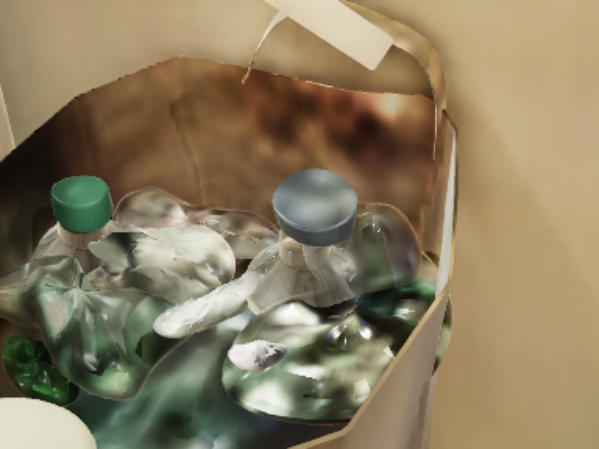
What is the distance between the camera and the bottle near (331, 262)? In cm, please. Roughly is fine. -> 67 centimeters
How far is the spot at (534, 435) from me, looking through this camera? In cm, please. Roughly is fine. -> 83 centimeters
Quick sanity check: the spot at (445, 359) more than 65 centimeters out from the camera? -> yep
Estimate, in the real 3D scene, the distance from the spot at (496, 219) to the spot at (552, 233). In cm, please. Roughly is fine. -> 3 centimeters
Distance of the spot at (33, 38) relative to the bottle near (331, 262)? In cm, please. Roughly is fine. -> 25 centimeters
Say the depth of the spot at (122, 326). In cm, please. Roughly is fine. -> 62 centimeters
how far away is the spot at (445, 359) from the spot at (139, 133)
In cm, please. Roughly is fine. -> 24 centimeters
